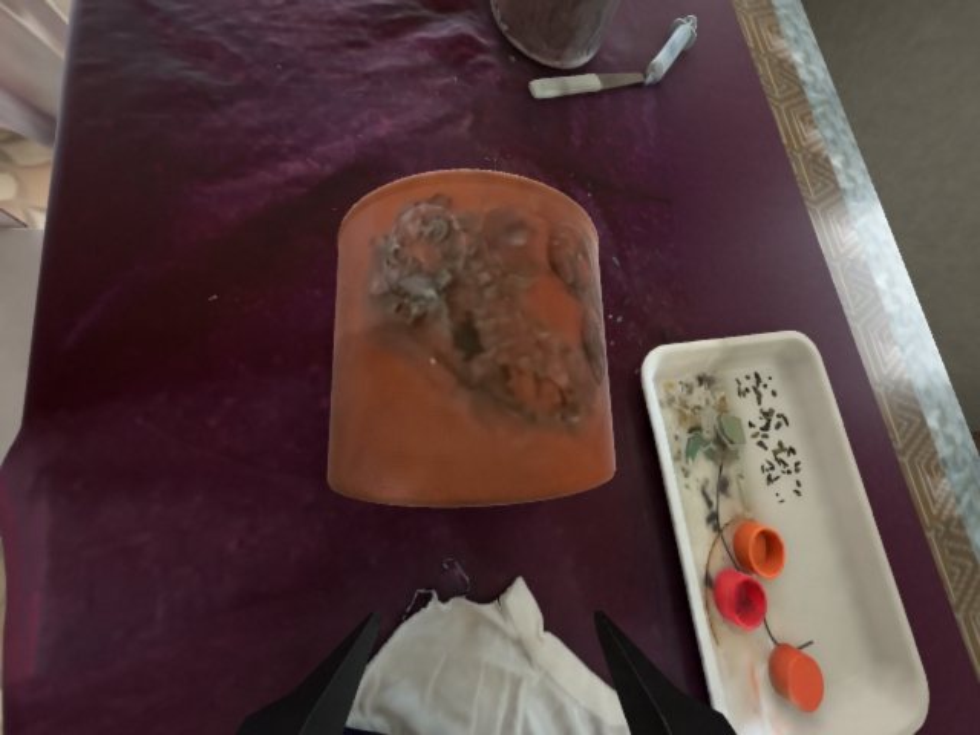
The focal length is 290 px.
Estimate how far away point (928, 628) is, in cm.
25.0
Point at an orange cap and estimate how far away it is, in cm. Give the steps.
Pixel: (807, 682)
Endpoints: (781, 696), (811, 657)
Span in the image = √((811 - 781)² + (696 - 657)²) = 49 px
True span ≈ 3.3 cm
Depth = focal length · true span / span in the image = 290 · 3.3 / 49 = 19.5 cm
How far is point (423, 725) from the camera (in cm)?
14.4
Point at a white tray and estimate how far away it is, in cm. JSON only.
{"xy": [847, 588], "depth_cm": 23.0}
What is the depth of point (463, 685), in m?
0.154
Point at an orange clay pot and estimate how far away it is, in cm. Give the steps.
Pixel: (513, 383)
Endpoints: (471, 170), (471, 506)
Span in the image = 506 - 170 = 336 px
True span ≈ 9.4 cm
Depth = focal length · true span / span in the image = 290 · 9.4 / 336 = 8.1 cm
